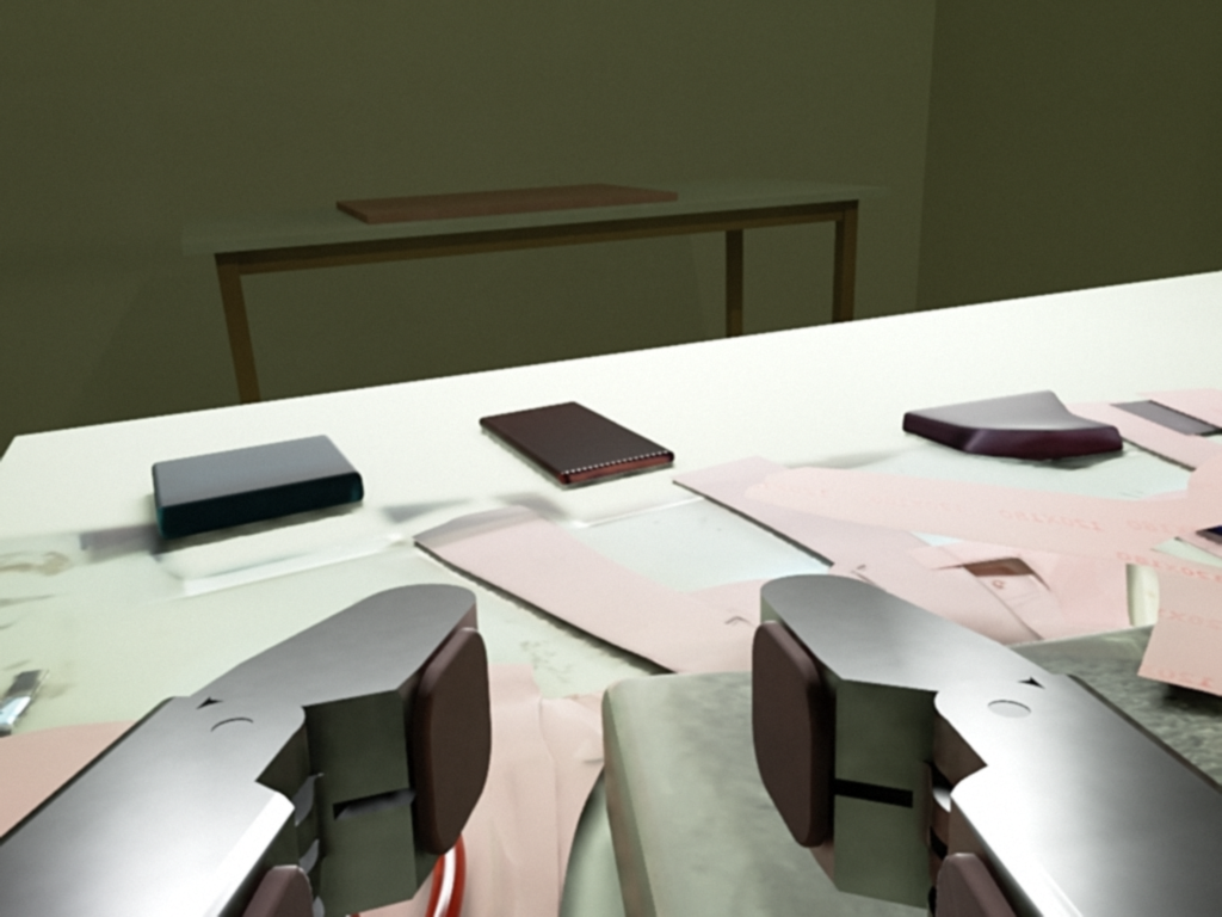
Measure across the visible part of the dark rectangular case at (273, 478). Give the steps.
Actual size ~ 10.8 cm
Endpoints: (155, 502), (351, 463)
Apparent size = sqrt((351 - 155)**2 + (502 - 463)**2) = 200 px
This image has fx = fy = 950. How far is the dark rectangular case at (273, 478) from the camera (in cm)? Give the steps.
Distance from the camera = focal length * actual size / apparent size = 950 * 10.8 / 200 = 51.3 cm
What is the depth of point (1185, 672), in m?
0.27
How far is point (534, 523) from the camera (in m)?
0.51
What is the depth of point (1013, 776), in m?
0.10
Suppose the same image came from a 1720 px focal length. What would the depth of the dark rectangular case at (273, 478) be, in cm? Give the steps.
Distance from the camera = focal length * actual size / apparent size = 1720 * 10.8 / 200 = 92.9 cm
